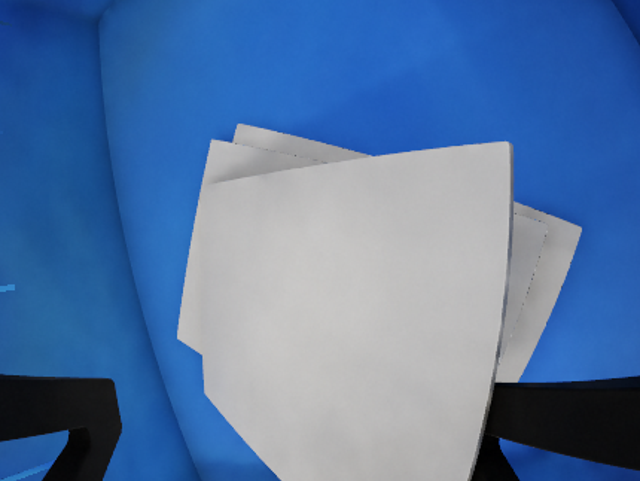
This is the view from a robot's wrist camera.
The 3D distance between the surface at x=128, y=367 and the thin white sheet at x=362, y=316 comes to 17.6 centimetres.
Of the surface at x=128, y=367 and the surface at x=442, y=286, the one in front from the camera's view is the surface at x=442, y=286.
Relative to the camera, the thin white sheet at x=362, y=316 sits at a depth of 8.6 centimetres.
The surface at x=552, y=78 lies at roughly 11.1 centimetres from the camera.
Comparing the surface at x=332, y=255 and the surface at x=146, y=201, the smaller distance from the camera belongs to the surface at x=332, y=255.
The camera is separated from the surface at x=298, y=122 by 16.0 centimetres.
